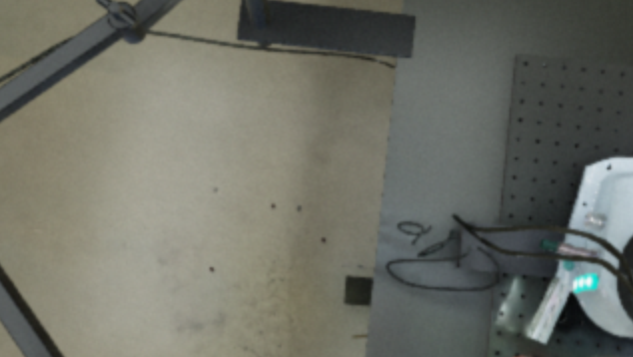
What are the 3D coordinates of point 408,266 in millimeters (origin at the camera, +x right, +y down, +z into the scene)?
(121, 116, 1040)

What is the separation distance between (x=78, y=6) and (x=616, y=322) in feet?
4.81

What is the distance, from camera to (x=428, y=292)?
103.8cm

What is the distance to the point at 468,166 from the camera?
1052mm

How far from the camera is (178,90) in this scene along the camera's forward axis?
189.0cm

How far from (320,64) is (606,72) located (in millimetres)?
935

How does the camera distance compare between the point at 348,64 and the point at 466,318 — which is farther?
the point at 348,64

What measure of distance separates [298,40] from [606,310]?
51.3cm

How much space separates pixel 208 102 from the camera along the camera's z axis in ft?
6.19

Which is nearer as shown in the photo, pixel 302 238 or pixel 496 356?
pixel 496 356

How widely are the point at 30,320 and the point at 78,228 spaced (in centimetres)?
124.8

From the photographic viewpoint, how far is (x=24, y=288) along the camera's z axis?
185.3 cm

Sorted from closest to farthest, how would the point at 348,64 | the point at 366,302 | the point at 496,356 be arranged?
the point at 496,356, the point at 366,302, the point at 348,64

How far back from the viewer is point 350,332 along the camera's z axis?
1.85m

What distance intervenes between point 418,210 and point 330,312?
0.85 metres

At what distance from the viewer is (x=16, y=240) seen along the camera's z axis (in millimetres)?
1862

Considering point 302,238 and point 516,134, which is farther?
point 302,238

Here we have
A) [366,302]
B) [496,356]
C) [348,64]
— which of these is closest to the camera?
[496,356]

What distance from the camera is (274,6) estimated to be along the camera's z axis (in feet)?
3.48

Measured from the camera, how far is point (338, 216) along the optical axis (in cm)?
186.7

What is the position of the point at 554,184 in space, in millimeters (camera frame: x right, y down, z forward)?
(310, 8, 1037)

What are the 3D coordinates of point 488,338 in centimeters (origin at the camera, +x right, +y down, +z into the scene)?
(22.2, 20.7, 102.8)

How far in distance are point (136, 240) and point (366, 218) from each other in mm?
549
